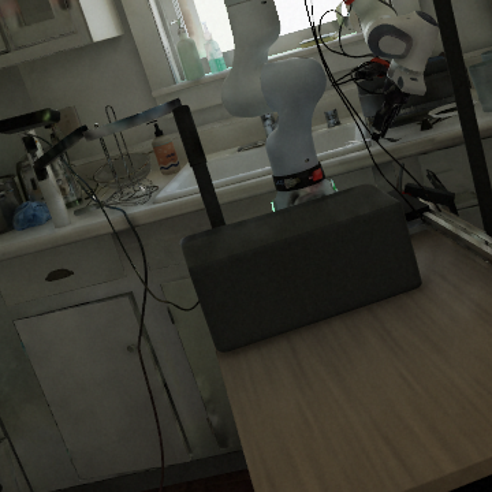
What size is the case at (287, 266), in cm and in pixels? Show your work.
Physical size ≈ 40.3 cm
Edge pixels: (198, 296), (408, 226)
Size in the image = √((408 − 198)² + (296 − 226)²) = 221 px
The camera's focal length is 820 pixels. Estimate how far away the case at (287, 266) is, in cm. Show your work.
Depth = focal length × physical size / size in the image = 820 × 40.3 / 221 = 149.5 cm
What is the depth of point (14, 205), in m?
2.52
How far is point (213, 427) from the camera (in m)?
2.50
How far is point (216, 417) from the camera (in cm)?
248.9
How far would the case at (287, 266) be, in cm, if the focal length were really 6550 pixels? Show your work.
Depth = focal length × physical size / size in the image = 6550 × 40.3 / 221 = 1194.4 cm
